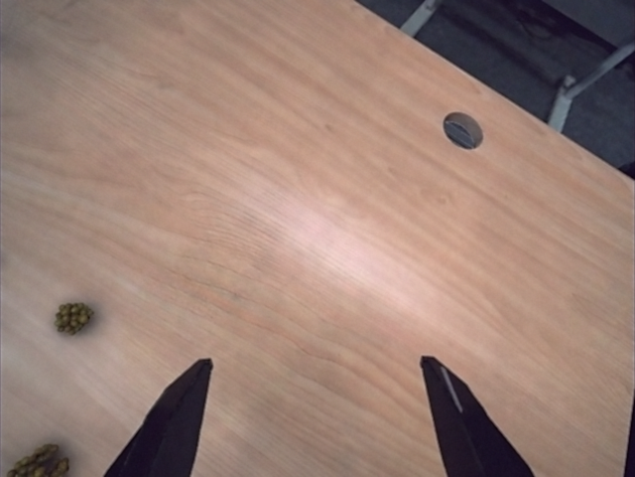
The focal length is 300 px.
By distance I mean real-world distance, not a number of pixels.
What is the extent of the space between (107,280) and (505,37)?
194.9 centimetres

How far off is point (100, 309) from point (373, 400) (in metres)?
0.209

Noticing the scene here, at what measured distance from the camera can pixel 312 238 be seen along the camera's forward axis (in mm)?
258

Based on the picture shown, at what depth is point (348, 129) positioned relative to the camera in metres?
0.302

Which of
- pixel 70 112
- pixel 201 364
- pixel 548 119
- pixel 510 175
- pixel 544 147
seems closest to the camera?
pixel 201 364

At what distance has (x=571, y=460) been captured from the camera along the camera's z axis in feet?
0.790

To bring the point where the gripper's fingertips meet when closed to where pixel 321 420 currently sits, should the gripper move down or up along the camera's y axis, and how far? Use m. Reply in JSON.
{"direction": "down", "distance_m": 0.081}

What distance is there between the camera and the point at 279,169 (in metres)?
0.273

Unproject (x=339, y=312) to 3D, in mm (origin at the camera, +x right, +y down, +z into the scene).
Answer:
(18, 60, 242)

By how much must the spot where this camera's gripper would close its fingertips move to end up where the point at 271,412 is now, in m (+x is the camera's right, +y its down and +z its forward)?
(-0.033, 0.073, 0.090)

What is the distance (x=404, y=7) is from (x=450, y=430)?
1.753 meters

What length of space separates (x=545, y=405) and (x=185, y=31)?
0.480 metres

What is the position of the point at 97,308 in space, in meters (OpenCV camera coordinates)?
(-0.155, 0.049, 0.210)

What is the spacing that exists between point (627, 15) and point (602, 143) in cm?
49.7

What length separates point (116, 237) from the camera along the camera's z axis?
0.746 ft

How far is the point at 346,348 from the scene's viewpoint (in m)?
0.235

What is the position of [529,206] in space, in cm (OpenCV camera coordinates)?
(22.5, -3.4, 31.7)

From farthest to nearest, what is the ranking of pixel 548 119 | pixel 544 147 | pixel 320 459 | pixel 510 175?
1. pixel 548 119
2. pixel 544 147
3. pixel 510 175
4. pixel 320 459

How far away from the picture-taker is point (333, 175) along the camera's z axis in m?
0.282

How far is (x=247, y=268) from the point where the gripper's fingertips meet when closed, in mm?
133

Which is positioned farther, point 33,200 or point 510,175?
point 510,175

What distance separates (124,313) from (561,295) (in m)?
0.381

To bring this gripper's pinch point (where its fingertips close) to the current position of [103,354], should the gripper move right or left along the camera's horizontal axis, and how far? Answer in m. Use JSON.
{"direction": "left", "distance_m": 0.145}

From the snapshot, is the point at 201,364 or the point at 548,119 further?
the point at 548,119

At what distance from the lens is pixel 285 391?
217 mm

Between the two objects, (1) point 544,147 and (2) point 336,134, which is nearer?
(2) point 336,134

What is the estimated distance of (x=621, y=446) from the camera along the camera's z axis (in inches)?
9.95
